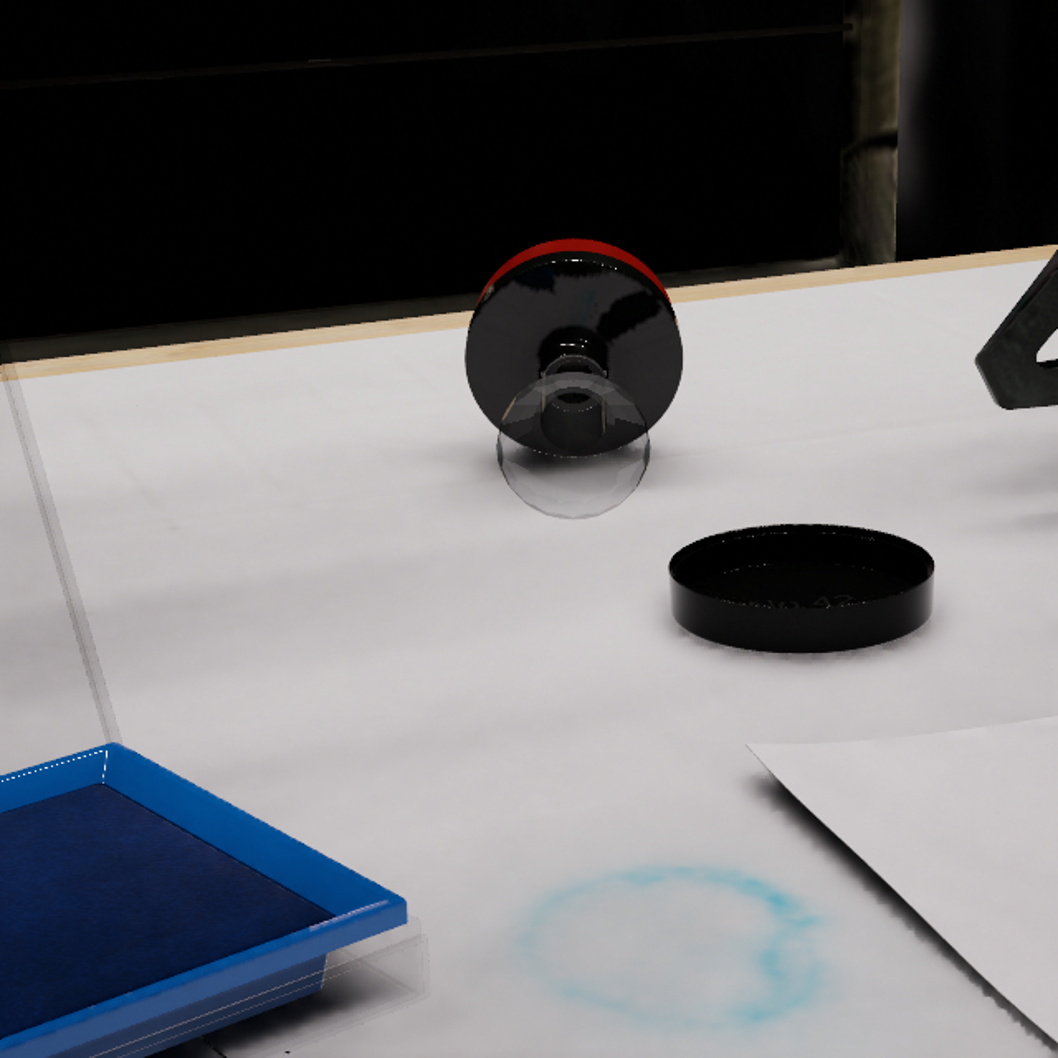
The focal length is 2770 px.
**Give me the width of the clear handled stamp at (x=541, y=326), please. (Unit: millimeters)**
51 millimetres.

